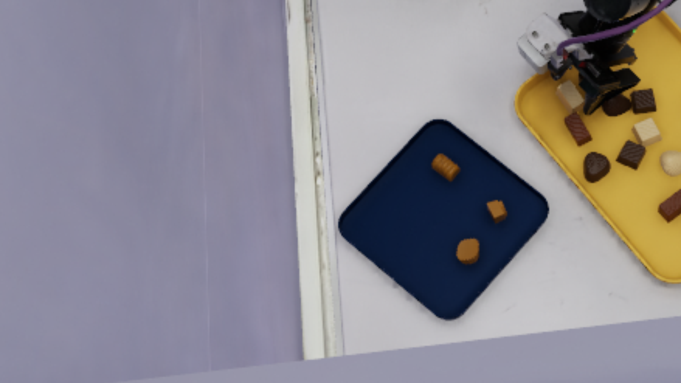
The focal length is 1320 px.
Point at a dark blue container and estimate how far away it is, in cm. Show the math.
Pixel: (413, 199)
Edges: (390, 277), (496, 158)
Span in pixels = √((496 − 390)² + (277 − 158)²) = 159 px
Real span ≈ 18.8 cm
Distance = focal length × real span ÷ span in pixels = 1320 × 18.8 ÷ 159 = 156.1 cm
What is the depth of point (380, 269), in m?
1.505
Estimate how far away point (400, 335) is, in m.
1.494
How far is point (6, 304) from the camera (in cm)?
68.4
